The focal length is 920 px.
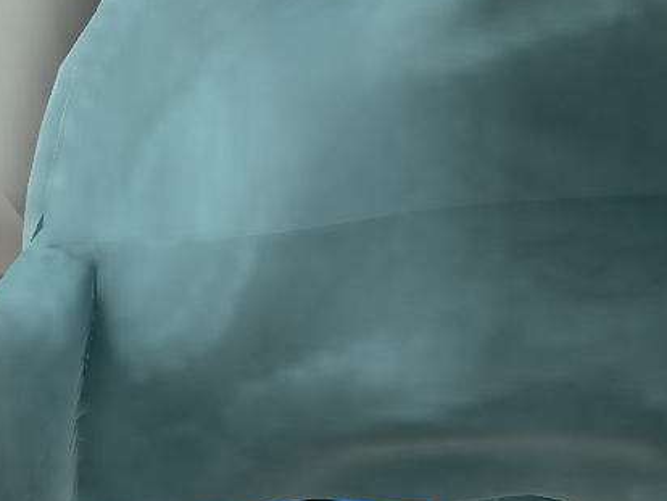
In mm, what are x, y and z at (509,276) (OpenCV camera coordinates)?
(16, 2, 83)

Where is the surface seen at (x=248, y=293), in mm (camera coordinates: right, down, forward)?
(-7, 3, 74)

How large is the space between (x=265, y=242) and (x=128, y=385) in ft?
0.08

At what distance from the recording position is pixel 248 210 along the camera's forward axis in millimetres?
72

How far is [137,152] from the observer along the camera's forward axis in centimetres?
7.8

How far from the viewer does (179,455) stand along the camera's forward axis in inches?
3.61

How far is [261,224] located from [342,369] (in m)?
0.02

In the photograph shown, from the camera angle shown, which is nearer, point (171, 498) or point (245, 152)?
point (245, 152)

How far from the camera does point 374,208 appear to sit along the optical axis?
7.6cm

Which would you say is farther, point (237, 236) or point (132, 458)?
point (132, 458)

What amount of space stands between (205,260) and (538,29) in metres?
0.03

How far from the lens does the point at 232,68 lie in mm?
73

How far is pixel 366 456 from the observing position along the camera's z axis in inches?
3.73

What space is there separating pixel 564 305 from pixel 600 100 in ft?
0.06

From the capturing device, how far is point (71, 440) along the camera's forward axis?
0.270 feet

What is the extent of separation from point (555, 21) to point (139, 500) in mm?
61

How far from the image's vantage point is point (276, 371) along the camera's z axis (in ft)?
0.27

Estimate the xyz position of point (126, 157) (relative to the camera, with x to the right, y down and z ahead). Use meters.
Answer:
(-0.017, -0.008, 0.079)

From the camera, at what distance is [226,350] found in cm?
7.8

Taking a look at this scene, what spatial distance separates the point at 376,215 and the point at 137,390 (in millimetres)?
28
